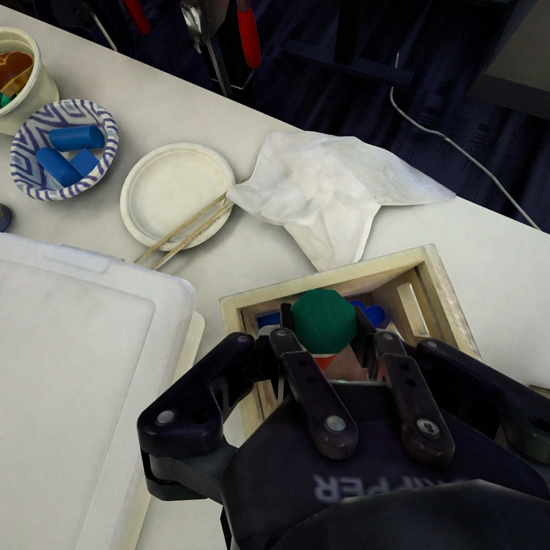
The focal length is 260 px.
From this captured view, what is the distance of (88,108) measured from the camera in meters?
0.349

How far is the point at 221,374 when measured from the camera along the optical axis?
96 mm

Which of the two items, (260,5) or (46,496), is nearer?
(46,496)

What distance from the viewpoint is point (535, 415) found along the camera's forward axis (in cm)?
8.0

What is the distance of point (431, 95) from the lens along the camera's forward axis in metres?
1.188

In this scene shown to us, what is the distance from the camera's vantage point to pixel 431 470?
2.54 inches

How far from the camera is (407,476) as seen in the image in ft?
0.208

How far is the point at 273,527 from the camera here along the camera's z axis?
5.3 centimetres

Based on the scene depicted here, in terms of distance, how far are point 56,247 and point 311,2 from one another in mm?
1877

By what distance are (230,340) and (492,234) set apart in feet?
1.090

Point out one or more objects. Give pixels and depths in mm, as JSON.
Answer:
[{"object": "long blue block", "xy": [45, 158], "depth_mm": 343}, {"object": "crumpled napkin", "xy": [335, 215], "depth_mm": 288}]

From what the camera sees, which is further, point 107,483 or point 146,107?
point 146,107

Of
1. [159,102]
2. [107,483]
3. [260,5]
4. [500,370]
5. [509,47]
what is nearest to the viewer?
[107,483]

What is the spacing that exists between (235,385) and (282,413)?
0.147ft

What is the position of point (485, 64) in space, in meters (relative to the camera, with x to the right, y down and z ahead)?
(0.874, -0.876, 1.078)

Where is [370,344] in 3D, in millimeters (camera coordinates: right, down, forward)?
(48, 35, 130)

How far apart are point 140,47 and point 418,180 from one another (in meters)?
1.839

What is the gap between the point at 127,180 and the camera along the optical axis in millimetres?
338
